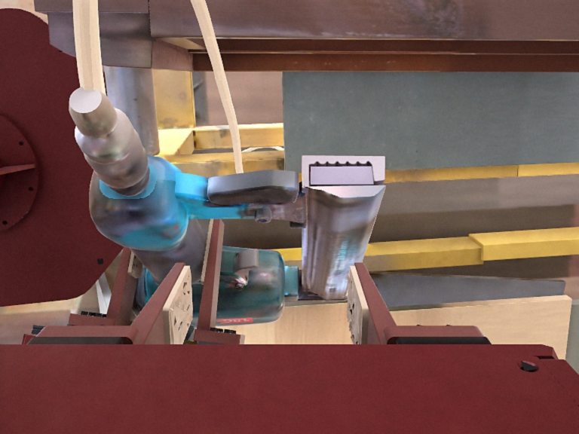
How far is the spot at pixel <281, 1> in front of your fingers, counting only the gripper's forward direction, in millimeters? 175 mm.
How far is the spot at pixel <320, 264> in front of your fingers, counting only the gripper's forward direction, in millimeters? 117 mm.
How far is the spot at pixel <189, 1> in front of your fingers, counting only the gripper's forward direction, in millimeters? 171 mm.
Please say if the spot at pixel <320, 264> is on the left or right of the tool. Right.
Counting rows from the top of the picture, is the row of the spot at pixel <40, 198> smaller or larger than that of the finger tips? Smaller.
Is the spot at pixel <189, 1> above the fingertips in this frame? Yes.
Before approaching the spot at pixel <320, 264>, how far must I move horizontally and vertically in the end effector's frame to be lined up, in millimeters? 27 mm to the right and 33 mm down.
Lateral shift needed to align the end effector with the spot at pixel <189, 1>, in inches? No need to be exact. 2 in to the left.
